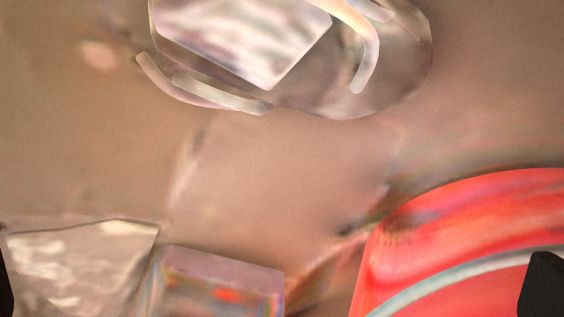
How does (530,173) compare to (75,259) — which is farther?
(75,259)

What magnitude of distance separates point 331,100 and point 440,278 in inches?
2.20

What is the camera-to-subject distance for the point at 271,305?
254mm

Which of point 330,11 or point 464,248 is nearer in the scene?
point 330,11

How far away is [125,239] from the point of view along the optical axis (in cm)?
25.3

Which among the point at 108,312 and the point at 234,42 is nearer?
the point at 234,42

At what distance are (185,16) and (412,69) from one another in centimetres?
5.8

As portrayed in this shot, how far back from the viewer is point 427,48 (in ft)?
0.525

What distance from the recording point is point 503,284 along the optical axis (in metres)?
0.178

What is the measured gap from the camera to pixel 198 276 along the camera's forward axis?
251 millimetres

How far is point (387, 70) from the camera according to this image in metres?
0.166

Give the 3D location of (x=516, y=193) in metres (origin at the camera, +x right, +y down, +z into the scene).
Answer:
(0.072, 0.011, 0.202)

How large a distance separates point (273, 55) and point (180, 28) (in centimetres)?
2.2

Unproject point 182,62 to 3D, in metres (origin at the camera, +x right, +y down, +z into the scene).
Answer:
(-0.025, -0.024, 0.167)

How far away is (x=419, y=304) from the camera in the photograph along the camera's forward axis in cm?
18.8

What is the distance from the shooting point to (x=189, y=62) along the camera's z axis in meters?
0.167

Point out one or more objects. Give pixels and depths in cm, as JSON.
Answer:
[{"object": "crumpled wrapper", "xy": [77, 276], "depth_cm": 27.8}]
